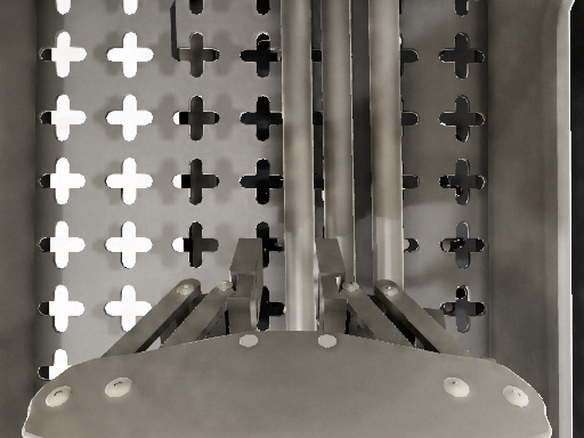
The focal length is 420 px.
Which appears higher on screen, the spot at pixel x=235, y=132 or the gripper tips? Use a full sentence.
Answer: In the photo, the spot at pixel x=235, y=132 appears higher than the gripper tips.
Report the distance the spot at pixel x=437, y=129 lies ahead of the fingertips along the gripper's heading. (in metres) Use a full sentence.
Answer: Counting only the direction the gripper points, the spot at pixel x=437, y=129 is ahead of the jaw tips by 0.055 m.
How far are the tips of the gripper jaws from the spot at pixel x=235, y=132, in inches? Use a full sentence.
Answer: The spot at pixel x=235, y=132 lies roughly 2.6 in from the fingertips.
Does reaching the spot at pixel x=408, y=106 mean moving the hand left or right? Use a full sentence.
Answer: The side of the gripper that the spot at pixel x=408, y=106 is on is the right.
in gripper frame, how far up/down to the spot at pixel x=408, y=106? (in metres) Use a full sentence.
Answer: In gripper coordinates, the vertical correction needed to align with the spot at pixel x=408, y=106 is 0.041 m up.
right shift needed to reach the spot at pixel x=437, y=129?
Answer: Yes.
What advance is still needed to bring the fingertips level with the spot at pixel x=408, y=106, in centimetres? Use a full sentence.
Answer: The along-axis distance from the fingertips to the spot at pixel x=408, y=106 works out to 5.9 cm.
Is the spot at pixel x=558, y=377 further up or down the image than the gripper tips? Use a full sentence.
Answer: In the image, the spot at pixel x=558, y=377 appears further down.
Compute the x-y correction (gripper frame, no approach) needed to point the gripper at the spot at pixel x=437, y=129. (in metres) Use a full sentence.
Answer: To center the spot at pixel x=437, y=129 on the tool axis, the gripper moves 0.062 m right and 0.032 m up.
